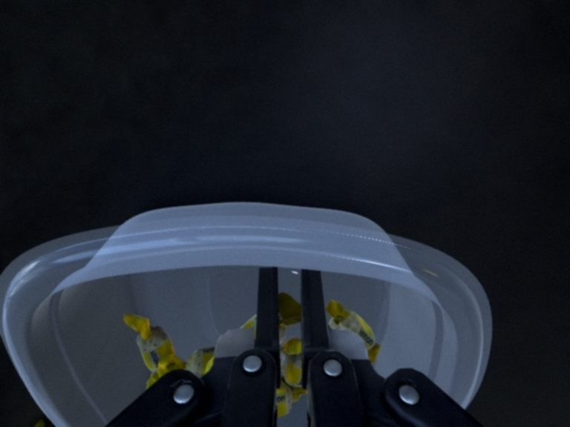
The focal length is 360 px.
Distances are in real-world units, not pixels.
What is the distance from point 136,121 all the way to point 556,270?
0.679 ft

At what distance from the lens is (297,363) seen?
0.642ft

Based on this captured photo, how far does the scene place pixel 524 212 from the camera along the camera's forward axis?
0.521 ft

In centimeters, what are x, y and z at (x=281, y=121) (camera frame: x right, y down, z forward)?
(-0.1, -3.5, 13.5)

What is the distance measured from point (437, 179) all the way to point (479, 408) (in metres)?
0.20

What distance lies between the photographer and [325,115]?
13.4 cm

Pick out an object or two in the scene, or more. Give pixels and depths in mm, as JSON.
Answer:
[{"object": "yellow wrapped candy", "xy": [148, 336], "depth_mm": 179}]

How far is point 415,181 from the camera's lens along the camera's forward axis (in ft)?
0.49

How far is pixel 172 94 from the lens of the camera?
5.10 inches

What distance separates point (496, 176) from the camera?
0.488 ft

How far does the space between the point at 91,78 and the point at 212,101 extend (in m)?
0.04

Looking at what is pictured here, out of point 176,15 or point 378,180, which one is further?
point 378,180

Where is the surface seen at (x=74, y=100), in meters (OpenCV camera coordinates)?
(-0.077, -0.042, 0.131)

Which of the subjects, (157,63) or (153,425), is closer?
(153,425)

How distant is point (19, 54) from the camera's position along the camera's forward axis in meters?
0.12

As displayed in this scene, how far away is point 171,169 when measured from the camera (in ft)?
0.48

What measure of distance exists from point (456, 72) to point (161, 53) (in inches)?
4.07

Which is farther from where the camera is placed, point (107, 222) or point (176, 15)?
point (107, 222)
